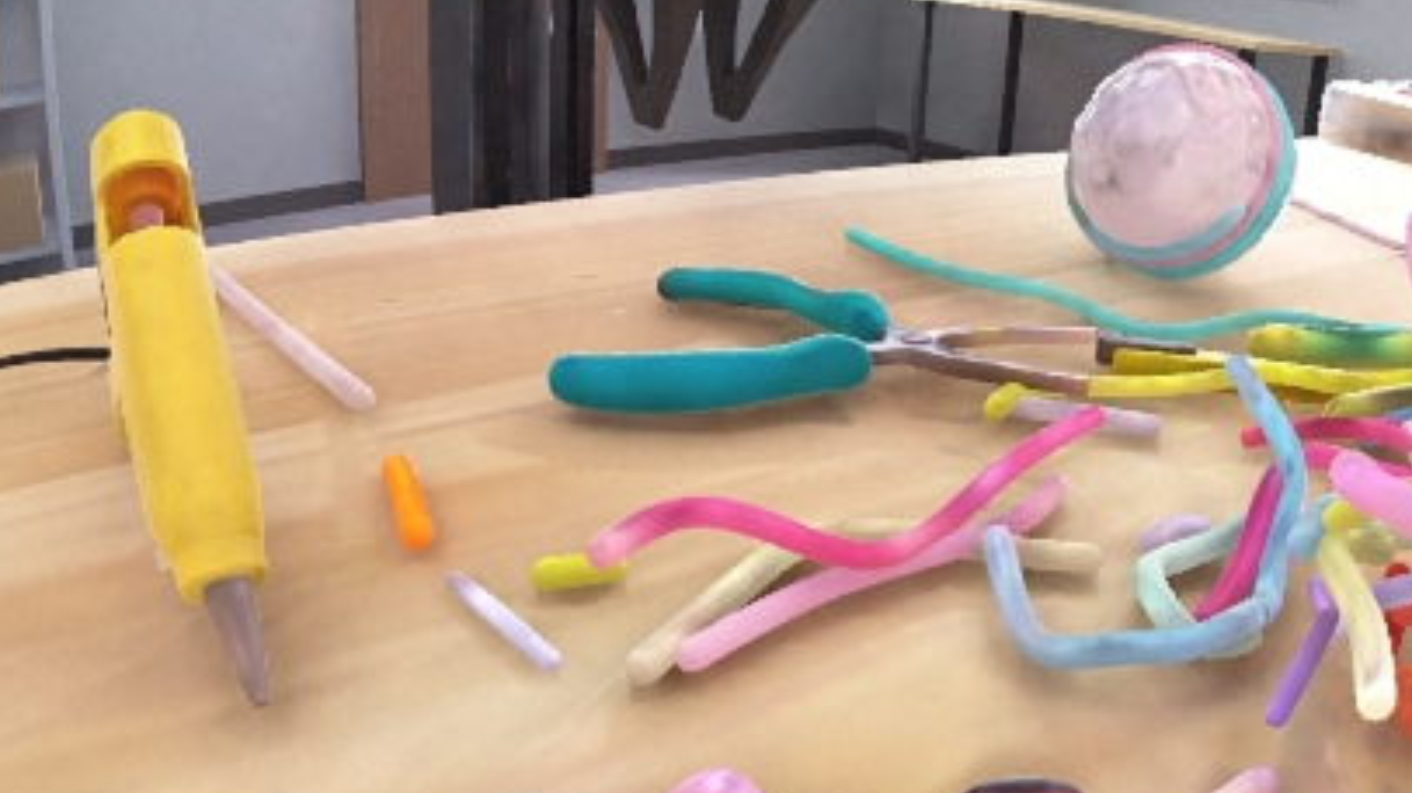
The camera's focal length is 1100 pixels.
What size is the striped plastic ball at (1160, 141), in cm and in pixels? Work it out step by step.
Actual size ≈ 9.9 cm
Opposite edges: (1102, 83), (1262, 243)
Apparent size = √((1262 - 1102)² + (243 - 83)²) = 226 px
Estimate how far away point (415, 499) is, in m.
0.243
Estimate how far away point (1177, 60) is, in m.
0.450
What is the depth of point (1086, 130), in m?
0.468
